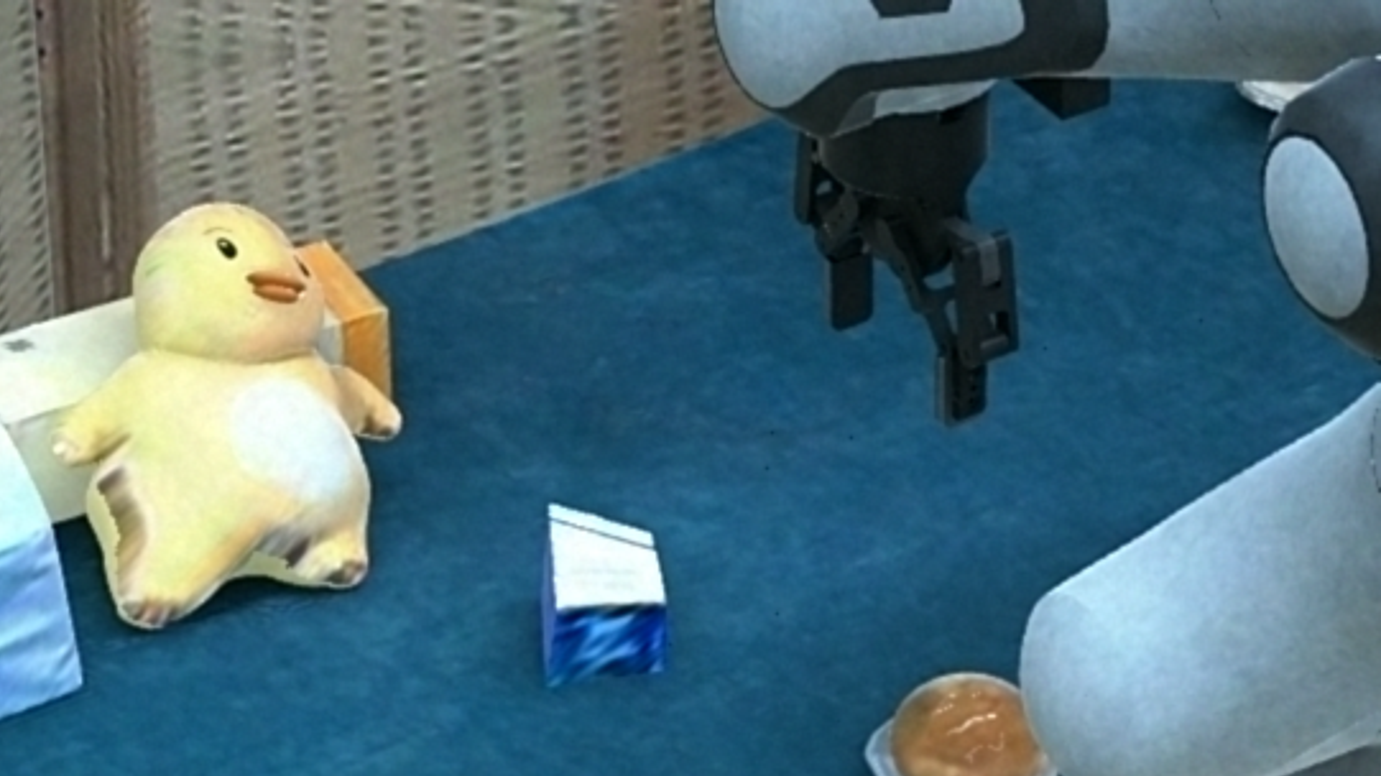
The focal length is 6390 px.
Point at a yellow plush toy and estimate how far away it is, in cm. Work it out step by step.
Location: (231, 384)
Edge pixels: (145, 248), (288, 581)
Apparent size = √((288 − 145)² + (581 − 248)²) = 362 px
True size ≈ 18.1 cm
Depth = focal length × true size ÷ apparent size = 6390 × 18.1 ÷ 362 = 319.5 cm
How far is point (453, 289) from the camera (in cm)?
339.5
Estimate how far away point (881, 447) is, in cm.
327.4
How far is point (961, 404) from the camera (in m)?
2.820
